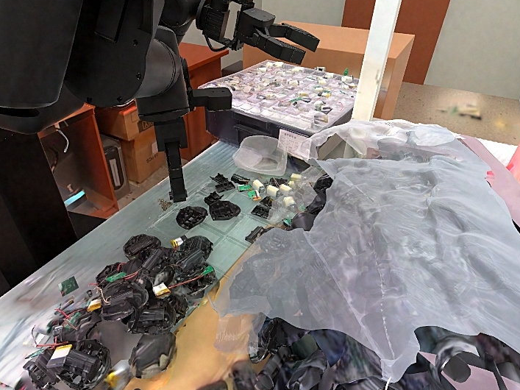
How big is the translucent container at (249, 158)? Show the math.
True size ≈ 11.4 cm
Edge pixels: (237, 149), (286, 159)
Size in the image = √((286 − 237)² + (159 − 149)²) = 50 px
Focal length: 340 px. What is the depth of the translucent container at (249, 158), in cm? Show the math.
Distance from the camera = focal length × true size ÷ size in the image = 340 × 11.4 ÷ 50 = 77.5 cm
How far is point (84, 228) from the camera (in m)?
1.249
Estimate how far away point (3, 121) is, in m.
0.604
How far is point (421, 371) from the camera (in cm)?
33.1
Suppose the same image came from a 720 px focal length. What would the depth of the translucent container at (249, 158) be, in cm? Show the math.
Distance from the camera = focal length × true size ÷ size in the image = 720 × 11.4 ÷ 50 = 164.2 cm
